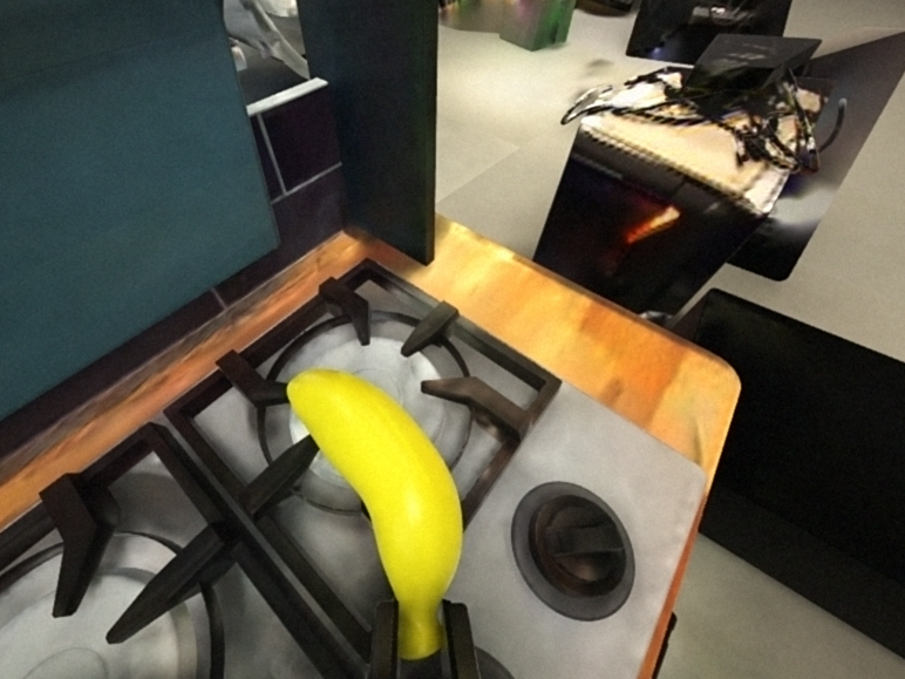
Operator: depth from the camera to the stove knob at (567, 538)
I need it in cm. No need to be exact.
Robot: 13 cm
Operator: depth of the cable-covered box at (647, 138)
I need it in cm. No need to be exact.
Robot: 53 cm
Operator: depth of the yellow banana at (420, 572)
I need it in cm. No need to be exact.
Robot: 10 cm
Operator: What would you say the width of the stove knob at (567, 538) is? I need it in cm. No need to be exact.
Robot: 3 cm
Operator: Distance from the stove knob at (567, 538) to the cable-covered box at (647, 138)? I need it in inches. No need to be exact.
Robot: 24 in
